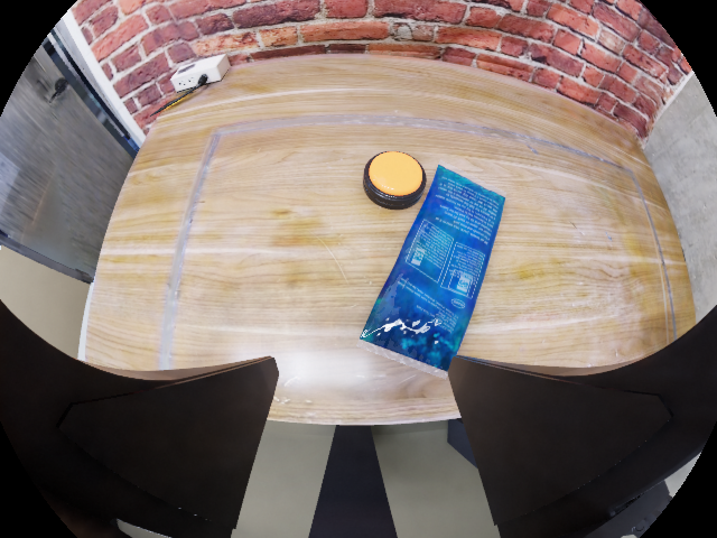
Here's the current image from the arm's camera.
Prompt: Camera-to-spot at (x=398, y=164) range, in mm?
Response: 343 millimetres

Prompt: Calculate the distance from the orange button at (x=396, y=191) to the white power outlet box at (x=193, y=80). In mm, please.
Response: 580 millimetres

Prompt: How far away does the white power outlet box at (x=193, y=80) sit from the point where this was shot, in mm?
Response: 445 millimetres

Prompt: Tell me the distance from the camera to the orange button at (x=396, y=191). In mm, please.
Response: 332 millimetres

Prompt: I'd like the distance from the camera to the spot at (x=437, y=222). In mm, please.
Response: 345 millimetres

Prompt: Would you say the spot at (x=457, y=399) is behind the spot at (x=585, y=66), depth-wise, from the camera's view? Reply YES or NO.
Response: NO

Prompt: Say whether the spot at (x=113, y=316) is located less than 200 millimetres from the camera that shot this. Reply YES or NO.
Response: NO

